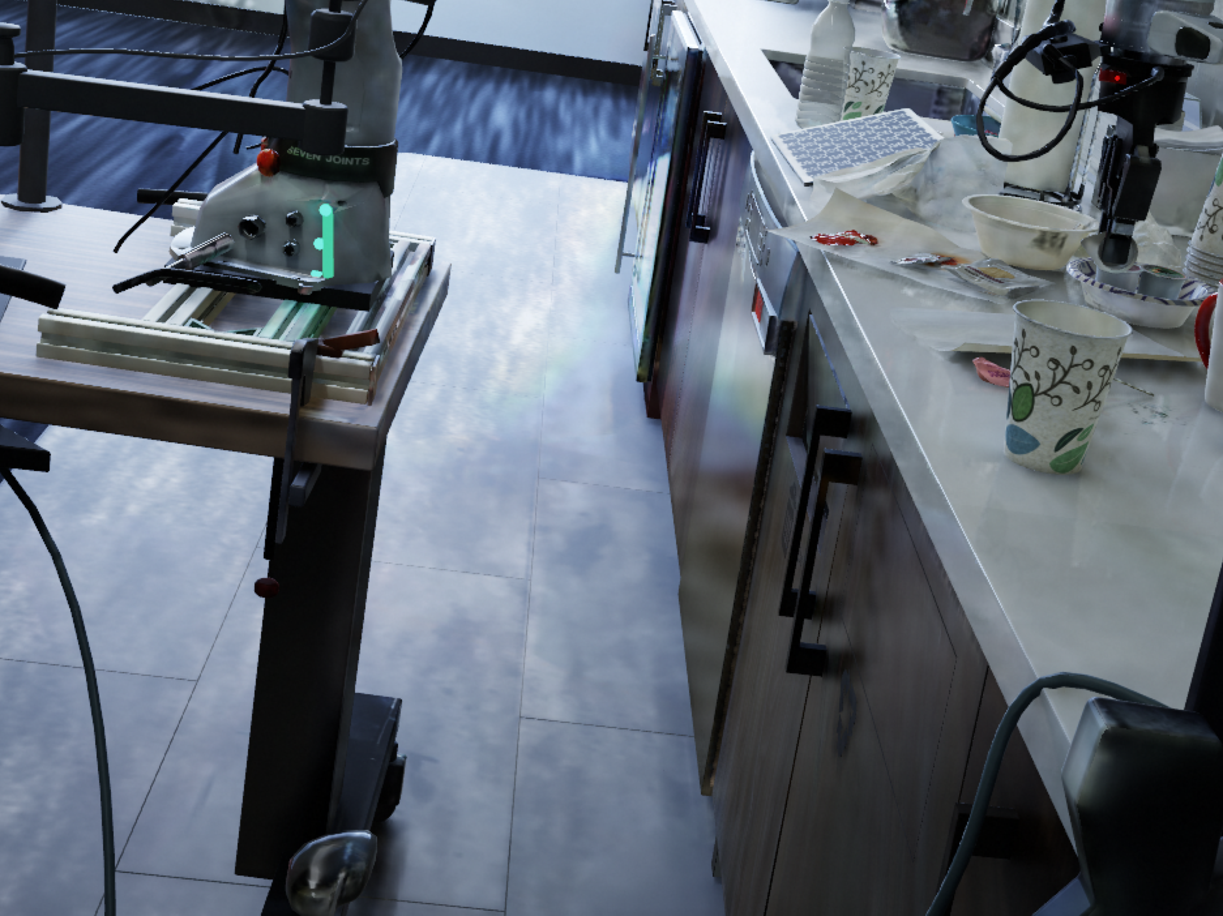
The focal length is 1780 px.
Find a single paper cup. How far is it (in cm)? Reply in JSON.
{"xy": [1065, 362], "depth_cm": 129.8}
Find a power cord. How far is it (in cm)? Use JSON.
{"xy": [48, 539], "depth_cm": 159.0}
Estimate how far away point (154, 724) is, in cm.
242.1
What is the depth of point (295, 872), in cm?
177.3
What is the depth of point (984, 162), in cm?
214.0
